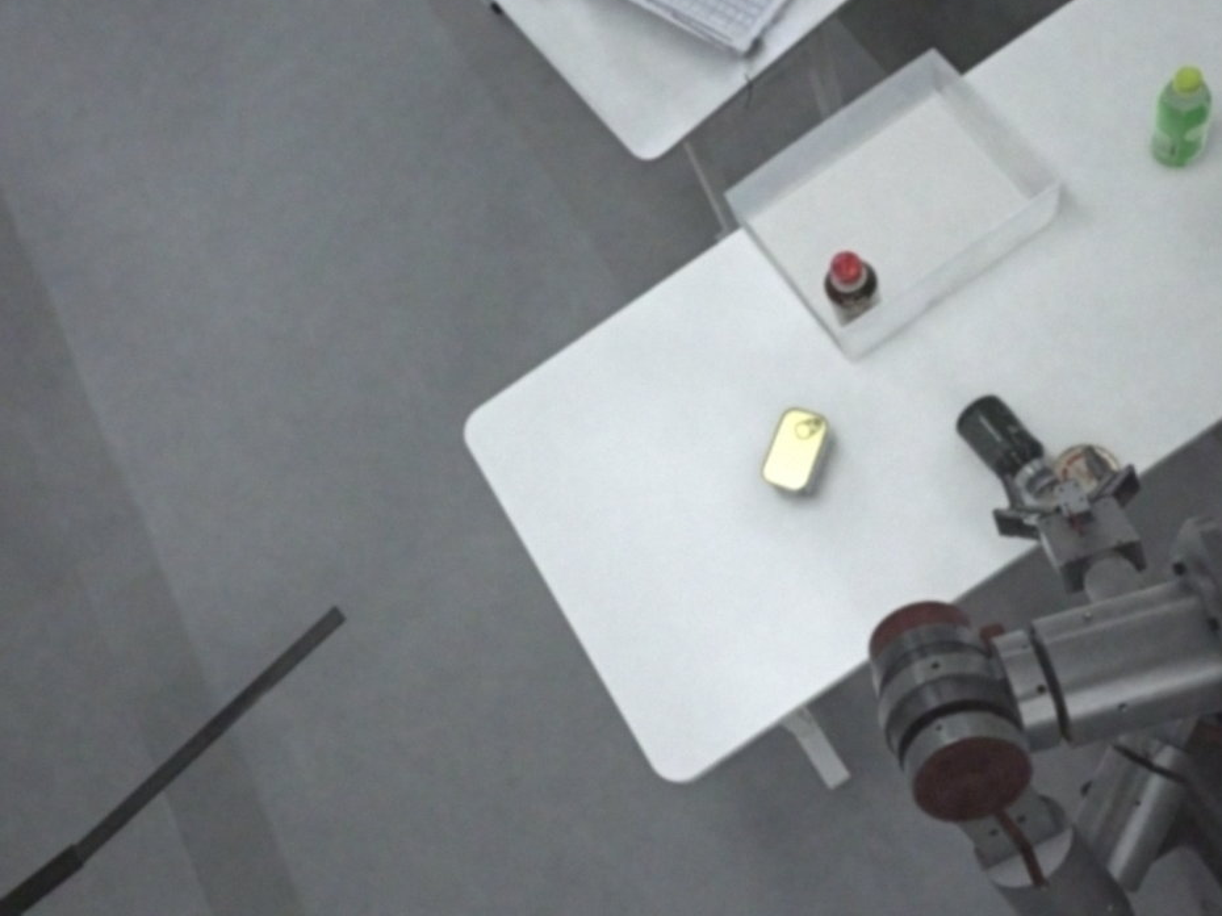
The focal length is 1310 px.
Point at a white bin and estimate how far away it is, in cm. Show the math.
Pixel: (957, 183)
Edge pixels: (784, 280), (1006, 123)
Size in pixels = sqrt((1006 - 784)**2 + (280 - 123)**2) = 272 px
Real size ~ 34.0 cm
Distance = focal length * real size / size in pixels = 1310 * 34.0 / 272 = 163.8 cm
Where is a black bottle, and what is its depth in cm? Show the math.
Pixel: (992, 442)
Edge pixels: (967, 403), (1033, 476)
Size in pixels = sqrt((1033 - 967)**2 + (476 - 403)**2) = 98 px
Real size ~ 11.7 cm
Distance = focal length * real size / size in pixels = 1310 * 11.7 / 98 = 156.4 cm
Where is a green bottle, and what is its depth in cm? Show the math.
Pixel: (1175, 116)
Edge pixels: (1155, 119), (1208, 126)
Size in pixels = sqrt((1208 - 1155)**2 + (126 - 119)**2) = 53 px
Real size ~ 6.2 cm
Distance = focal length * real size / size in pixels = 1310 * 6.2 / 53 = 153.2 cm
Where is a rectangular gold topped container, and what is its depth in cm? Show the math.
Pixel: (798, 458)
Edge pixels: (782, 492), (811, 411)
Size in pixels = sqrt((811 - 782)**2 + (492 - 411)**2) = 86 px
Real size ~ 10.5 cm
Distance = focal length * real size / size in pixels = 1310 * 10.5 / 86 = 159.9 cm
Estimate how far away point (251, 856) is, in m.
2.478
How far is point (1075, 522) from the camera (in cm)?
132.6
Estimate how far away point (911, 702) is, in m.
1.009
